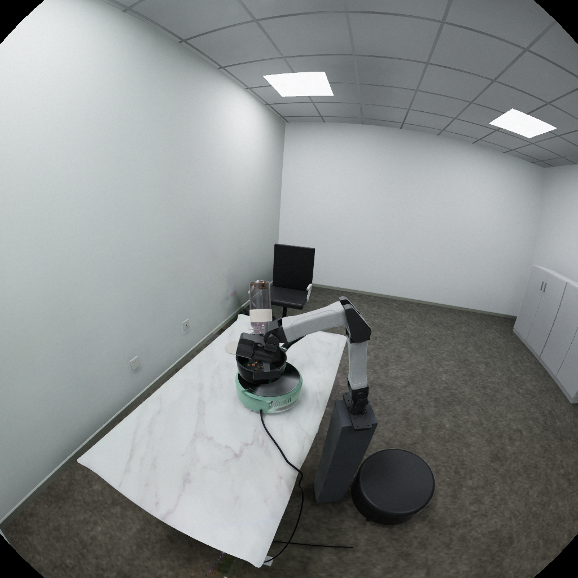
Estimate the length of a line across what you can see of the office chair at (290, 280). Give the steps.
True span: about 43.6 cm
Opposite edges: (272, 279), (312, 283)
Apparent span = sqrt((312 - 272)^2 + (283 - 279)^2) = 40 px
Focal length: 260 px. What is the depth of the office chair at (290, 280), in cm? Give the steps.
Depth = focal length * true span / apparent span = 260 * 43.6 / 40 = 283.4 cm
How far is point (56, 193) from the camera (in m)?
0.871
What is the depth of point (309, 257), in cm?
265.2
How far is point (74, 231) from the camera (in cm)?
103.6
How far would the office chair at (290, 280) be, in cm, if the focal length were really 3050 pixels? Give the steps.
Depth = focal length * true span / apparent span = 3050 * 43.6 / 40 = 3324.5 cm
